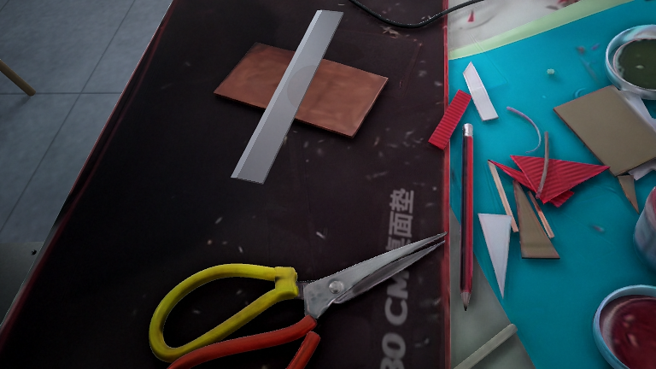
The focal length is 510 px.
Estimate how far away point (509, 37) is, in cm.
45.4
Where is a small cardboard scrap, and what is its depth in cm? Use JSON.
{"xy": [530, 248], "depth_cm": 33.3}
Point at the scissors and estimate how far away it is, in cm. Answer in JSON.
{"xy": [354, 278], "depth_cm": 33.1}
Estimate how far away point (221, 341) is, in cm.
32.4
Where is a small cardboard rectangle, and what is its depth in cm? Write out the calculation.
Position in the image: (619, 120)
Endpoints: (582, 96), (643, 164)
Size in pixels = sqrt((643 - 582)^2 + (164 - 96)^2) = 91 px
Real size: about 7.2 cm
Distance = focal length * real size / size in pixels = 510 * 7.2 / 91 = 40.4 cm
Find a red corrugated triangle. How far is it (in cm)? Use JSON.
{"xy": [560, 183], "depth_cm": 35.4}
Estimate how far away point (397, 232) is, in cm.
35.4
